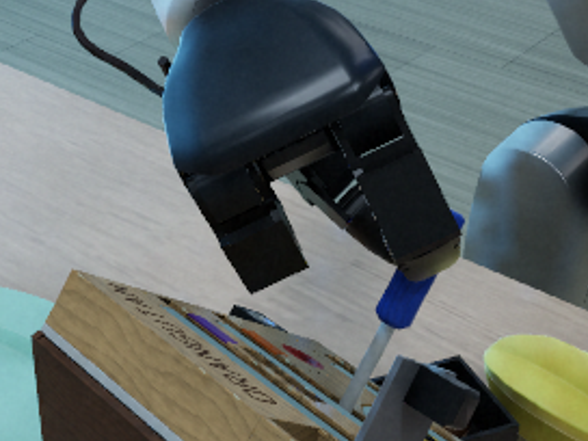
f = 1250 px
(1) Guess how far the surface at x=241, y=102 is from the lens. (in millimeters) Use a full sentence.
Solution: In camera coordinates, the surface at x=241, y=102 has a depth of 460 mm.
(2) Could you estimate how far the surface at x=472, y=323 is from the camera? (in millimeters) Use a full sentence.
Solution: The surface at x=472, y=323 appears at a camera distance of 771 mm.
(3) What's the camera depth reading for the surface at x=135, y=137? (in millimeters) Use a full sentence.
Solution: The surface at x=135, y=137 has a depth from the camera of 955 mm.
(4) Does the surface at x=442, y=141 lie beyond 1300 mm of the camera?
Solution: Yes.
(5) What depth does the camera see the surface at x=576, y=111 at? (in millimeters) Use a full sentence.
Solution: Along the camera's viewing axis, the surface at x=576, y=111 is 962 mm out.
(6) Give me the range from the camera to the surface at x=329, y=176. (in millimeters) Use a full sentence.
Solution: The camera is separated from the surface at x=329, y=176 by 519 mm.
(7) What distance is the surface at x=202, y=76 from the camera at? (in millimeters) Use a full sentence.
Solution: Looking through the camera, the surface at x=202, y=76 is about 476 mm away.
